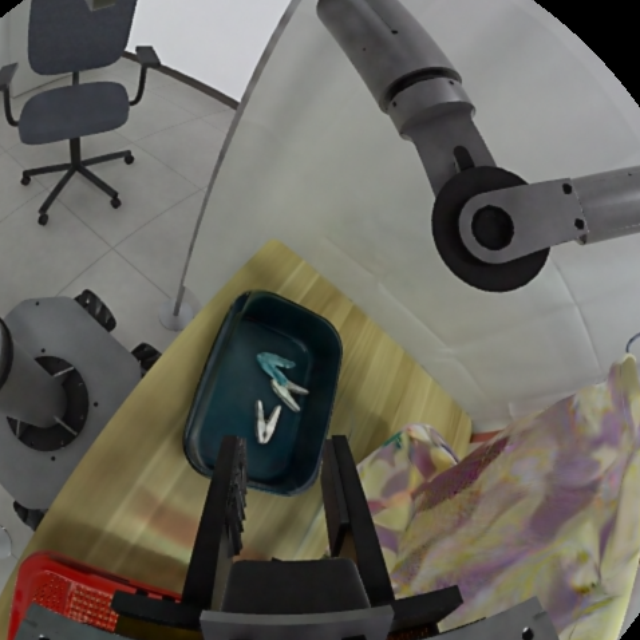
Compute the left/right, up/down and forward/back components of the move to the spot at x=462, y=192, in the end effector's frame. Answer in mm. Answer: 80 mm right, then 124 mm up, then 23 mm forward
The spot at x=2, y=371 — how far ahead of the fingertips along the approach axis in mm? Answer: 159 mm
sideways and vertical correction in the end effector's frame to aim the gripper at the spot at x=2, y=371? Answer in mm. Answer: 385 mm left, then 41 mm down
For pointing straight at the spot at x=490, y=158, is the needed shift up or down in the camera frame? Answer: Up
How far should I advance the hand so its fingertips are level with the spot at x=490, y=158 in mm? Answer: 63 mm
